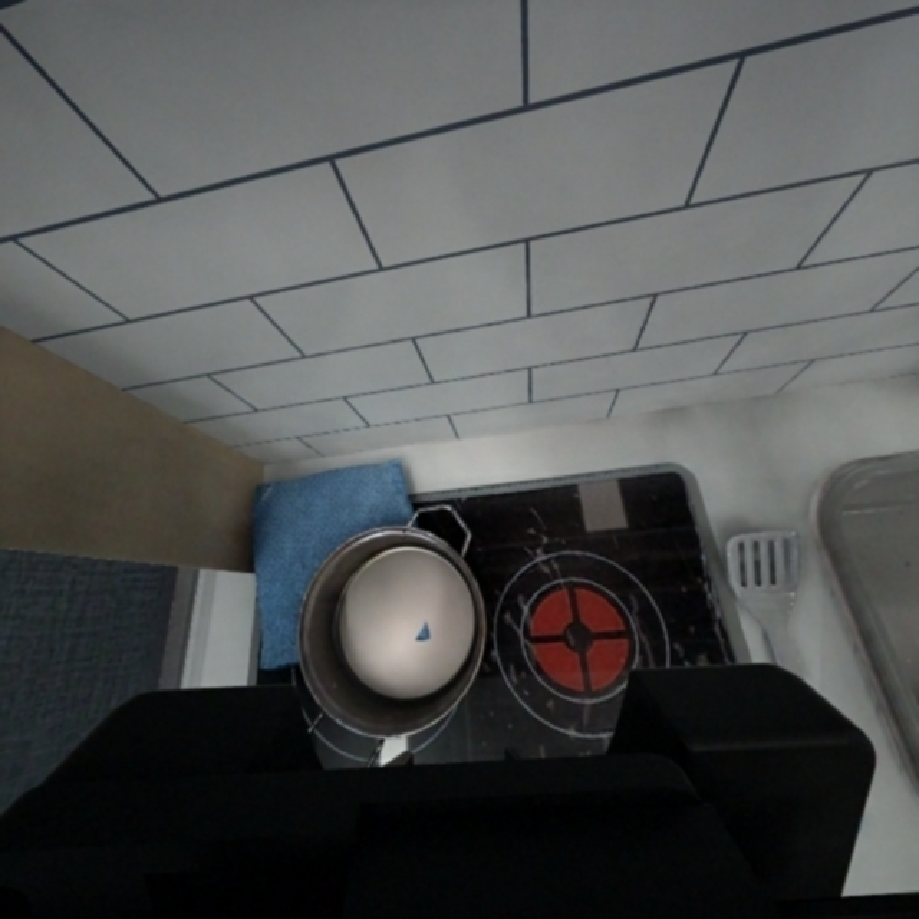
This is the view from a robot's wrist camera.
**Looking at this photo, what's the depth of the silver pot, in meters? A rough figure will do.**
0.23

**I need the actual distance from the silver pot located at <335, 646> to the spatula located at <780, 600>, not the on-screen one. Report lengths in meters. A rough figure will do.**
0.24

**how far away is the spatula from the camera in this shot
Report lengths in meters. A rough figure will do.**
0.21

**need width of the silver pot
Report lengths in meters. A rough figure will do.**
0.10

